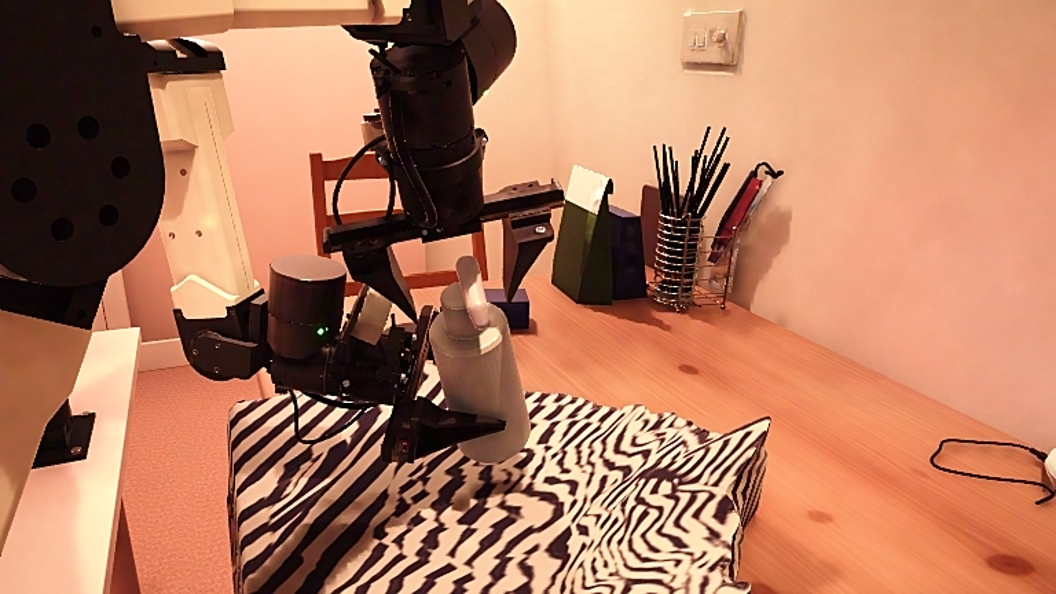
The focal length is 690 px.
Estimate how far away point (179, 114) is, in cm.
51.5
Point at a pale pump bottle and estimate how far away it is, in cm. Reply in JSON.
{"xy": [492, 382], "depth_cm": 55.9}
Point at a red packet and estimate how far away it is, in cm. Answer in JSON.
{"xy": [728, 237], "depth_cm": 110.4}
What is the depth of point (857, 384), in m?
0.902
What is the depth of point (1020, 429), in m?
0.781
